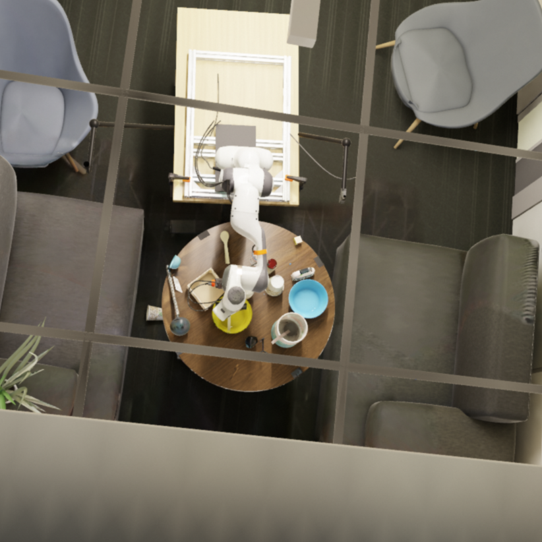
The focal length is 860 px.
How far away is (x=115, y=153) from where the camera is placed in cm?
211.2

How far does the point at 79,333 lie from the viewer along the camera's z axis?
2012mm

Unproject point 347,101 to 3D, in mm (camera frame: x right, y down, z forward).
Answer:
(457, -1018, 5203)

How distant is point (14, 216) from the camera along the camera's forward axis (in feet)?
14.234

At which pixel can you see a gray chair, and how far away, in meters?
(429, 90), 4.916 meters

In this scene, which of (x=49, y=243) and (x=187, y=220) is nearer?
(x=49, y=243)

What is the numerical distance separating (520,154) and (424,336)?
2412 mm

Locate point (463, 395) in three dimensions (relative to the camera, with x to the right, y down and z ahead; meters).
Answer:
(0.981, 0.638, 4.379)

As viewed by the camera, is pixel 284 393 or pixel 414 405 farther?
pixel 284 393

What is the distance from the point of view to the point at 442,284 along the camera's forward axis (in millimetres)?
4652

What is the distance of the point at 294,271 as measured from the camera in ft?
12.750

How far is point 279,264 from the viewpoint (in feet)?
12.747

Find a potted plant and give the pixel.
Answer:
[2,388]

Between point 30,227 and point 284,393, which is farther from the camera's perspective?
point 284,393

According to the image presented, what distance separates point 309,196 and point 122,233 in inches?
45.79

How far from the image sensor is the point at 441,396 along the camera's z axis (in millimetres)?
4531

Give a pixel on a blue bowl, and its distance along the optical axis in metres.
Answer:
(316, 297), 3.871 metres

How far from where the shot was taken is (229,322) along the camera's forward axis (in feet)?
12.317

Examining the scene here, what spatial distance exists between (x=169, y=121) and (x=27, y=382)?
1.774m

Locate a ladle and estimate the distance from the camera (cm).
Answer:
(181, 326), 370.1 cm

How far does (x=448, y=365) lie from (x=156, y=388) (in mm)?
1582
